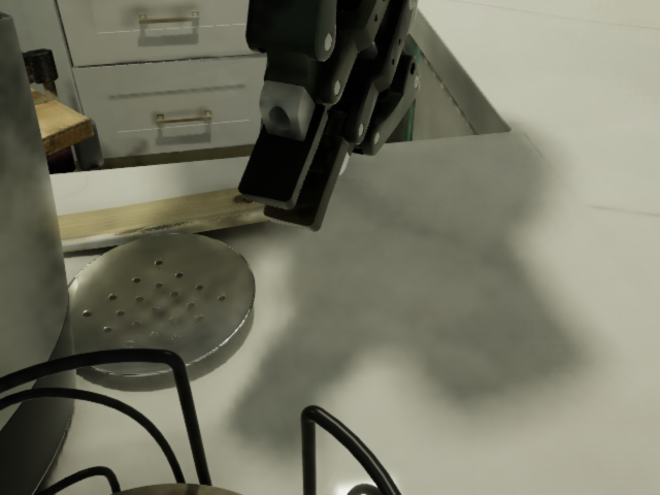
Pick the farther one: point column 108, row 47 or the black wire holder seen at column 135, row 358. Reply in plain English. Farther: point column 108, row 47
Range to point column 528, row 289? Roughly is fine. Reply in plain English. 12 inches from the camera.
What's the distance to point column 215, row 314 from the camera position? Roughly is fine. Reply in plain English. Estimated at 11 inches.
Camera-wise, point column 296, row 287 or point column 121, row 121, which is closer? Reply in plain English. Point column 296, row 287, it seems.
